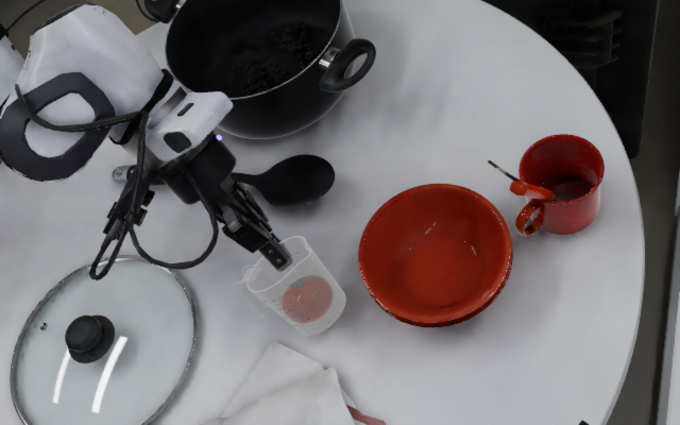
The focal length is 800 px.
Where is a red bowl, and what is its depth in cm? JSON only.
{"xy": [461, 249], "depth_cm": 89.6}
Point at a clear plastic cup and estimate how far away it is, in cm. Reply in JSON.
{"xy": [301, 303], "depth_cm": 85.0}
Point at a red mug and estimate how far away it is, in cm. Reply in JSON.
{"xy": [563, 152], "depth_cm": 88.5}
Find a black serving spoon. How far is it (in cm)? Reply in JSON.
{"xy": [291, 179], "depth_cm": 102.5}
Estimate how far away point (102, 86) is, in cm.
77.9
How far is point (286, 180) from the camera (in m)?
1.027
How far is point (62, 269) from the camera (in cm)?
106.1
